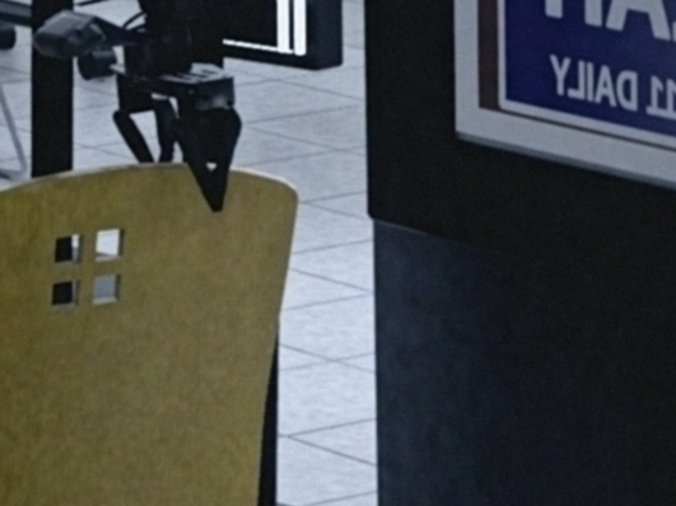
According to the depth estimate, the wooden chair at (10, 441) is 4.35 m from the camera.
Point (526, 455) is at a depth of 3.74 m.
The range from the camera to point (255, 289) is 4.43 m.
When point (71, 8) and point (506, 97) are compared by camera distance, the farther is point (71, 8).
